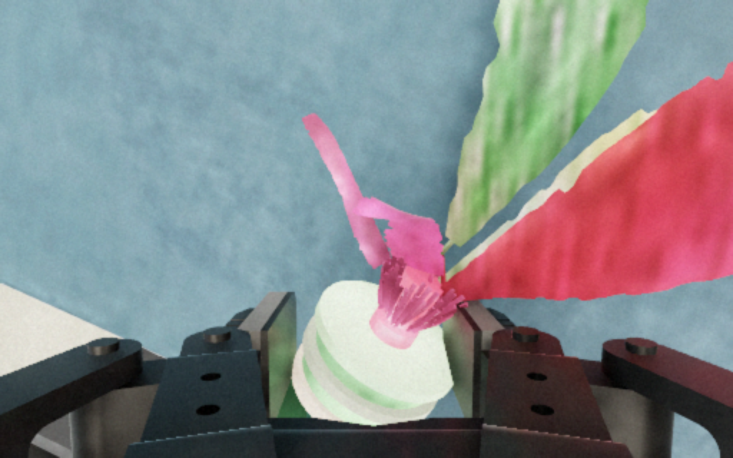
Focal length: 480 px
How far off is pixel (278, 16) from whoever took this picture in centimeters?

19

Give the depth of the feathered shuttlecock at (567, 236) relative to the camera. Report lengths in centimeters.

10

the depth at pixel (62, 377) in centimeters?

7

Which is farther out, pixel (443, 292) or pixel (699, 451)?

pixel (699, 451)

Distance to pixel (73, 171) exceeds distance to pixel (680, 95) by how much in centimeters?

14

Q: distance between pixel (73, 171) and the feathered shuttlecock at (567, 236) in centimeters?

23

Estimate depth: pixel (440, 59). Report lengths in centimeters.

18

